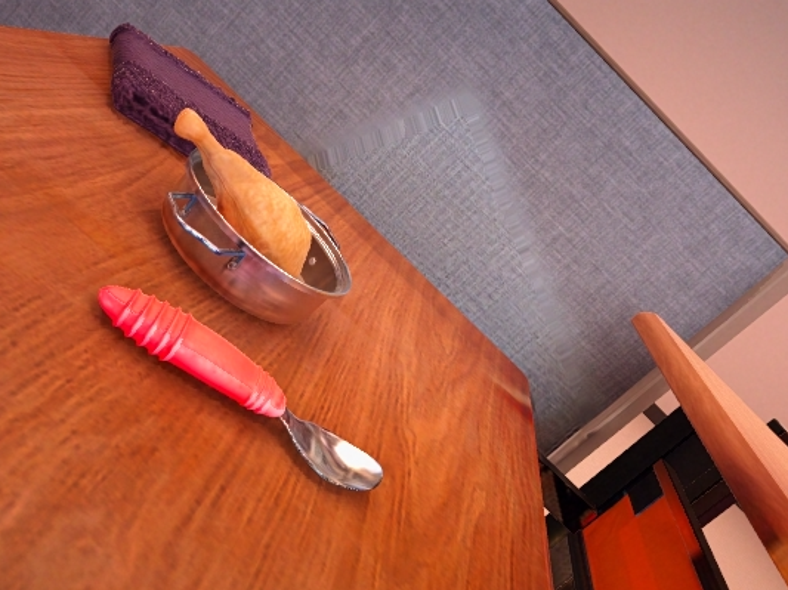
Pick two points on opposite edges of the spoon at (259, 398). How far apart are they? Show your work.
Physical size ≈ 13.1 cm
Endpoints: (103, 286), (379, 484)
Size in the image = √((379 − 103)² + (484 − 286)²) = 340 px
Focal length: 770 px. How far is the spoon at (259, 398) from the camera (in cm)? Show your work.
Depth = focal length × physical size ÷ size in the image = 770 × 13.1 ÷ 340 = 29.7 cm
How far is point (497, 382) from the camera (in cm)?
58.2
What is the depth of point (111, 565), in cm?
19.7
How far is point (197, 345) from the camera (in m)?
0.274
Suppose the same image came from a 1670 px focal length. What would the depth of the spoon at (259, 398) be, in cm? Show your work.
Depth = focal length × physical size ÷ size in the image = 1670 × 13.1 ÷ 340 = 64.3 cm
